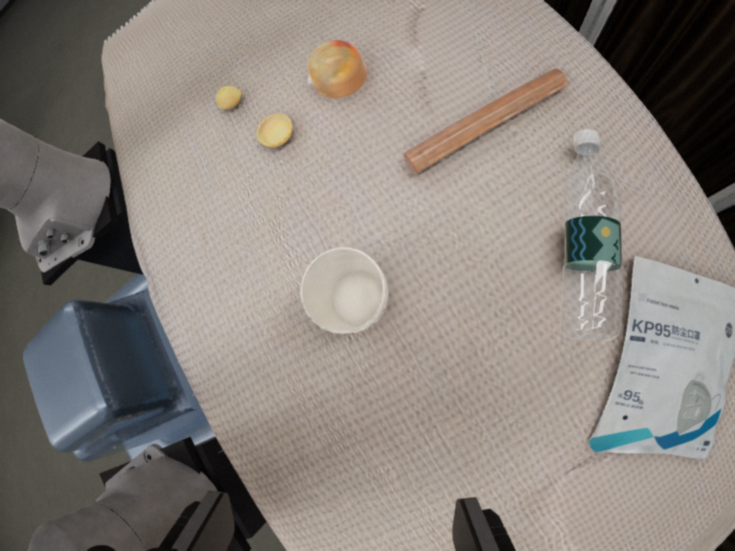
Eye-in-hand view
How far back from the lens is the shallow yellow round container at (275, 128)? Report lengths in inches. Roughly is fine.
I'd say 18 in.
depth of the brown wooden stick at (476, 121)
Report lengths in inches. Roughly is fine.
Close to 15 in.
please estimate depth for the clear plastic water bottle at (586, 310)
Report lengths in inches. Roughly is fine.
Close to 12 in.
If you measured from the camera, how much farther would point (359, 22) be than point (701, 397)? Report lengths in inches. Roughly is fine.
7 in more distance.
How far off is point (682, 57) from whoever took this picture? Report lengths in inches. Roughly is fine.
I'd estimate 19 in.
Which has the larger distance to the camera, point (48, 263) or point (421, 316)?
Point (48, 263), it's more distant.
What's the as-the-crow-flies distance from the brown wooden stick at (476, 121) to the shallow yellow round container at (275, 128)? Report lengths in inches. Roughly is fine.
Just about 10 in.
